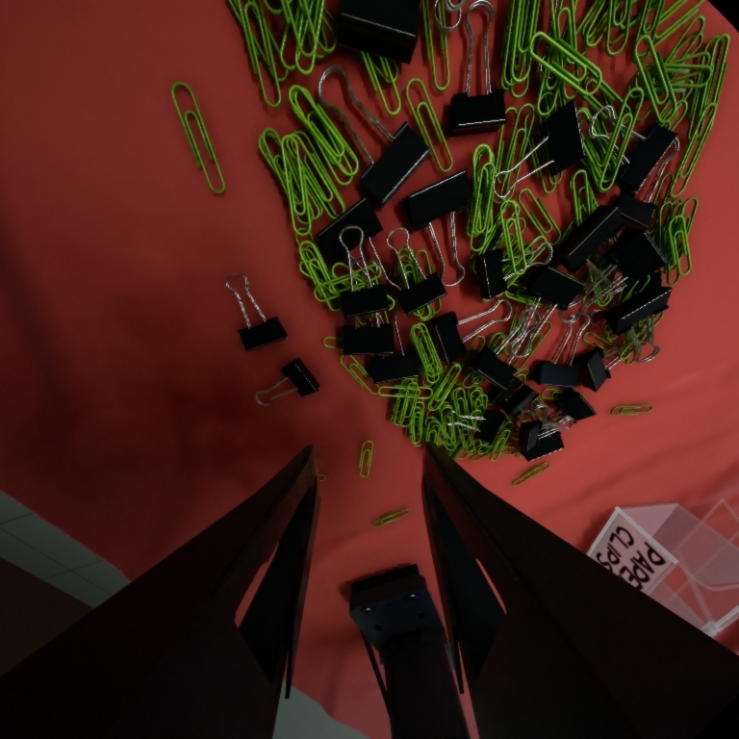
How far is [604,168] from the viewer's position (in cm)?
9.8

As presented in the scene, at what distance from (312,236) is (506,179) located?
87 mm

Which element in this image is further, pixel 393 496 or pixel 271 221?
pixel 393 496

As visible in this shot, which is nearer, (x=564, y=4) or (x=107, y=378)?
(x=564, y=4)

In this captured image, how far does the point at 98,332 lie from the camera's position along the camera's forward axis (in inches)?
4.23

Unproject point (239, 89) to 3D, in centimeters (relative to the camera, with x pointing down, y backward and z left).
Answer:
(-9.8, -8.5, 4.6)

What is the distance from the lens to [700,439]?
7.60 inches

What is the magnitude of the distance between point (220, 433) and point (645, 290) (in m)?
0.238

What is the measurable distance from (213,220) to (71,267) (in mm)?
57

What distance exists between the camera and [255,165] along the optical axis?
94mm

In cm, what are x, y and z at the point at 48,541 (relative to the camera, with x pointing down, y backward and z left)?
(80.7, -114.6, 150.8)

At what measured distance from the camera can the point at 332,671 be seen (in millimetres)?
302

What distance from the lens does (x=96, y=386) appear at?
0.385ft

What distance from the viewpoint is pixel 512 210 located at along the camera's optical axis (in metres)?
0.111

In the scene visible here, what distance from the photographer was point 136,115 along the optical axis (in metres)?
0.084

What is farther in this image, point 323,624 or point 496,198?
point 323,624

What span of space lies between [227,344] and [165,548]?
169 mm

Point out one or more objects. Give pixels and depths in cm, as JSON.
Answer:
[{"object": "green paper clip", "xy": [292, 19], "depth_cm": 7.4}, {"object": "black binder clip", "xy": [273, 332], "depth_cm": 11.5}]
